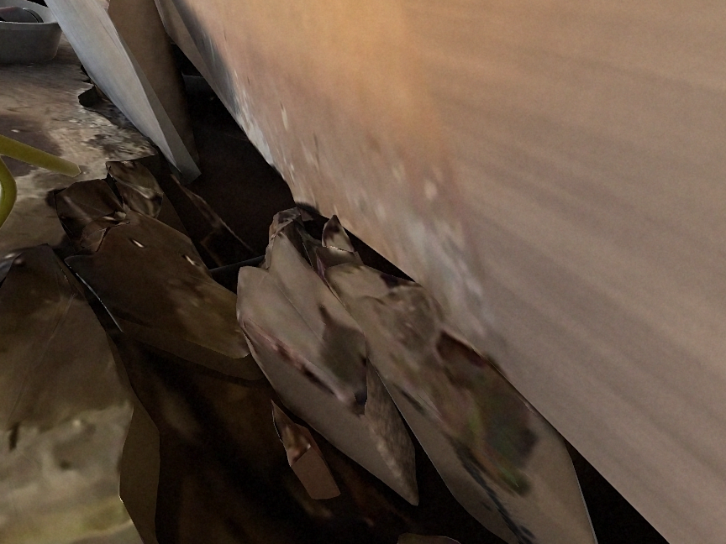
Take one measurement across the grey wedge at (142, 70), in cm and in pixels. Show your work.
Physical size ≈ 12.6 cm
Endpoints: (104, 93), (173, 52)
Size in the image = √((173 - 104)² + (93 - 52)²) = 80 px
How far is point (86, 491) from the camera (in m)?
0.15
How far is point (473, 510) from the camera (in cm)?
21.1
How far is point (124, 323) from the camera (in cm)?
21.3
